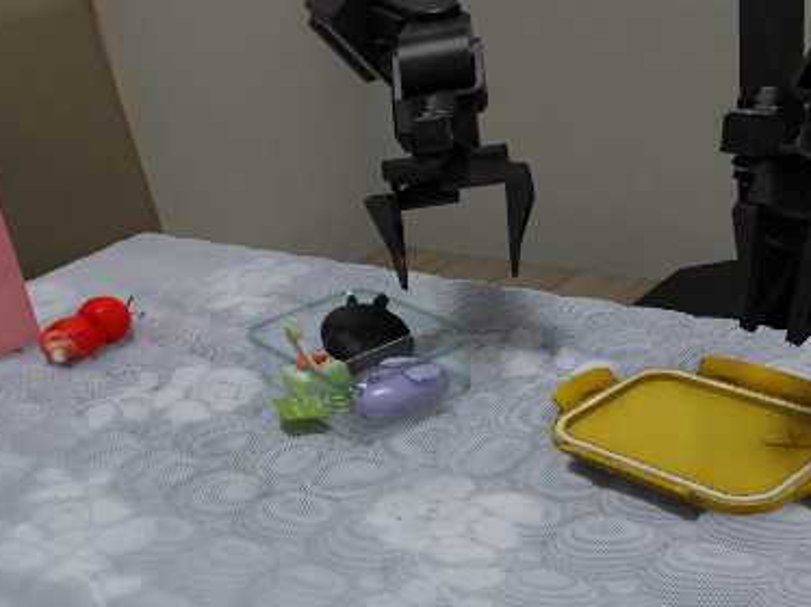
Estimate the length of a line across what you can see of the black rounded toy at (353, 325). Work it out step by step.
Physical size ≈ 6.6 cm
Edge pixels: (321, 340), (390, 310)
Size in the image = √((390 - 321)² + (340 - 310)²) = 75 px
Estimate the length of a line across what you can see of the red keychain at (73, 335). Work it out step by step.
Physical size ≈ 9.7 cm
Edge pixels: (41, 352), (127, 308)
Size in the image = √((127 - 41)² + (352 - 308)²) = 97 px
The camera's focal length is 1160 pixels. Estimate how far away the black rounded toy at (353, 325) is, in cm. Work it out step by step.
Distance = focal length × physical size / size in the image = 1160 × 6.6 / 75 = 102.1 cm
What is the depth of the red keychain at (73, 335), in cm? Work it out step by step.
Distance = focal length × physical size / size in the image = 1160 × 9.7 / 97 = 116.0 cm
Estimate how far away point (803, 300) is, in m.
0.702
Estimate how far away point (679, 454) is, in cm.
81.7
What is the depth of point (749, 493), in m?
0.760
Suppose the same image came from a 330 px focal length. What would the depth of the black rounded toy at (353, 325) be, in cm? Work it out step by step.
Distance = focal length × physical size / size in the image = 330 × 6.6 / 75 = 29.0 cm
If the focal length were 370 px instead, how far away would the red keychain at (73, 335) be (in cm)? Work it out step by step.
Distance = focal length × physical size / size in the image = 370 × 9.7 / 97 = 37.0 cm
